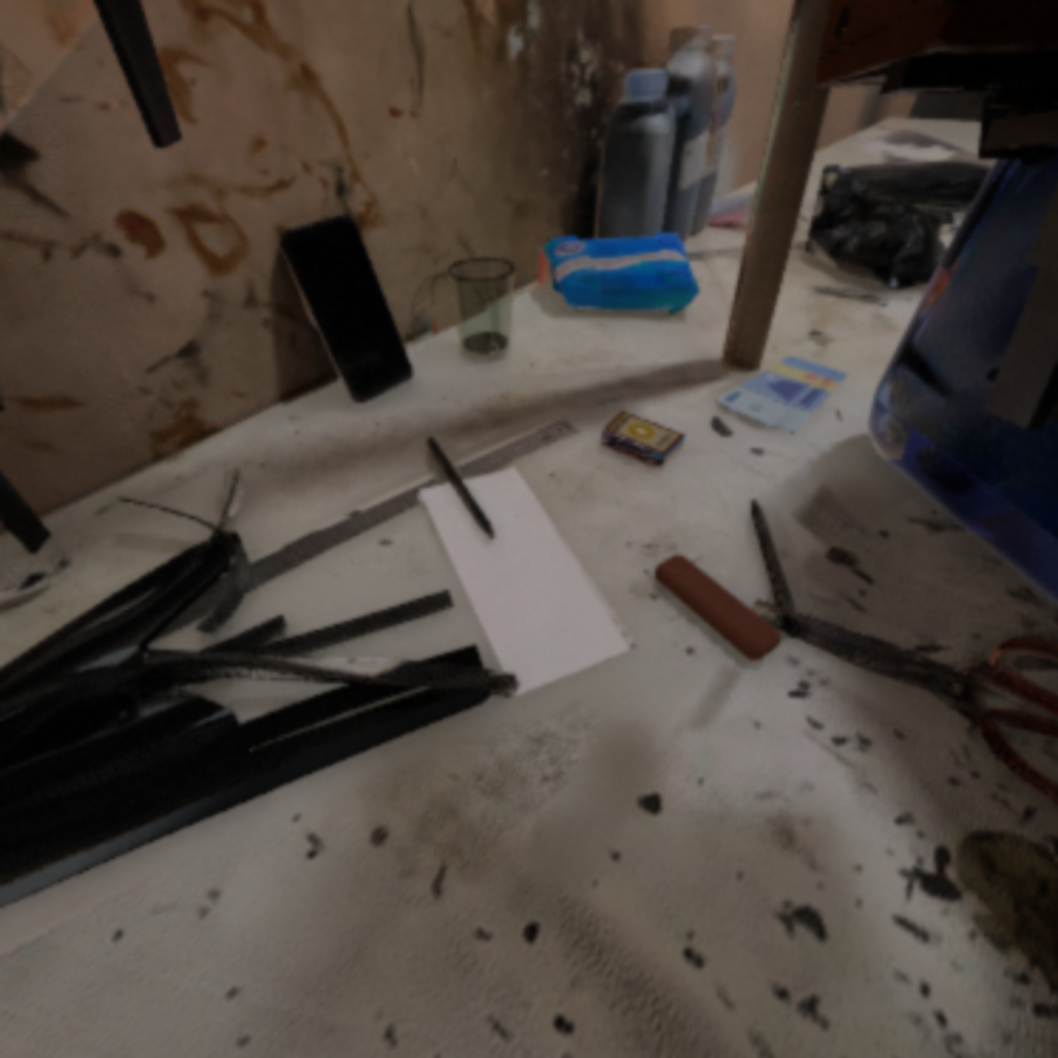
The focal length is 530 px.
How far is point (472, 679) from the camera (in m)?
0.283
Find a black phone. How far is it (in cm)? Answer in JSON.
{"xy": [353, 338], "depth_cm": 49.2}
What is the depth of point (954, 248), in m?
0.331
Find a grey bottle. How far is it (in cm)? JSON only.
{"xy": [639, 208], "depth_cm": 68.9}
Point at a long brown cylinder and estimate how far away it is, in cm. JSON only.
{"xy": [772, 248], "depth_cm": 45.5}
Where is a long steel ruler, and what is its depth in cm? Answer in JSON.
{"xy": [307, 551], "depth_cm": 36.7}
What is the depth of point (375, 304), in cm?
50.2
